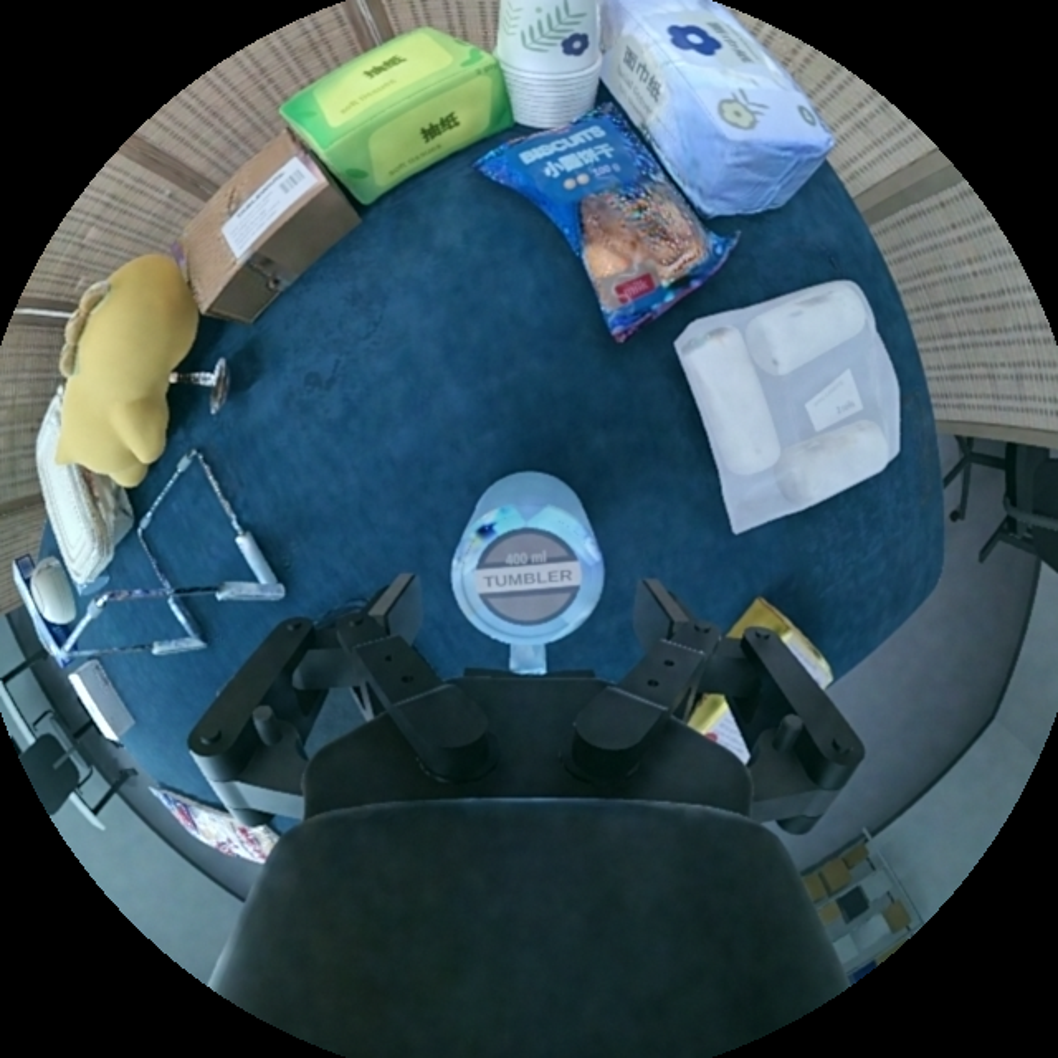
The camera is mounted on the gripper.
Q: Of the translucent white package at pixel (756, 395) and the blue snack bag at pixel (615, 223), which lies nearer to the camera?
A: the blue snack bag
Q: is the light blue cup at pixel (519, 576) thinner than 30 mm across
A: no
